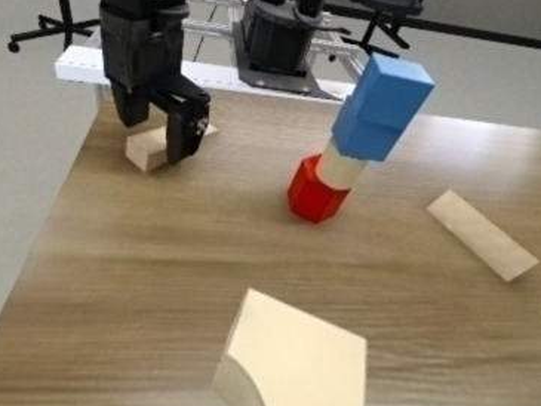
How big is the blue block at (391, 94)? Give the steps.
Actual span ≈ 3.8 cm
Endpoints: (384, 125), (400, 59)
Span in the image = √((400 − 384)² + (125 − 59)²) = 68 px
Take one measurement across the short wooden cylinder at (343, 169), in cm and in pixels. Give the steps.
Actual span ≈ 2.9 cm
Endpoints: (321, 155), (356, 178)
Span in the image = √((356 − 321)² + (178 − 155)²) = 42 px
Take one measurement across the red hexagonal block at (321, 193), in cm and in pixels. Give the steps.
Actual span ≈ 4.2 cm
Endpoints: (295, 176), (340, 205)
Span in the image = √((340 − 295)² + (205 − 176)²) = 54 px
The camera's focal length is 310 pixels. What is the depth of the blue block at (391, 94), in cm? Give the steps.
Depth = focal length × actual span / span in the image = 310 × 3.8 / 68 = 17.3 cm
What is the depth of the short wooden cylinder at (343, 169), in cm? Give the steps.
Depth = focal length × actual span / span in the image = 310 × 2.9 / 42 = 21.4 cm
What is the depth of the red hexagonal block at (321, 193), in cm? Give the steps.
Depth = focal length × actual span / span in the image = 310 × 4.2 / 54 = 24.1 cm
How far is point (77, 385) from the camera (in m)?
0.150
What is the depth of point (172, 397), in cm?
15.3
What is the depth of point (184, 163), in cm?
27.6
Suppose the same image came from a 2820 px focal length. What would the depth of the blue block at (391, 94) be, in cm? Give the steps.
Depth = focal length × actual span / span in the image = 2820 × 3.8 / 68 = 157.6 cm
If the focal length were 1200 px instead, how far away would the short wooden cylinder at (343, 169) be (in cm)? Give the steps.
Depth = focal length × actual span / span in the image = 1200 × 2.9 / 42 = 82.9 cm
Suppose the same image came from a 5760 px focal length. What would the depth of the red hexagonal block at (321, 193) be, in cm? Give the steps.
Depth = focal length × actual span / span in the image = 5760 × 4.2 / 54 = 448.0 cm
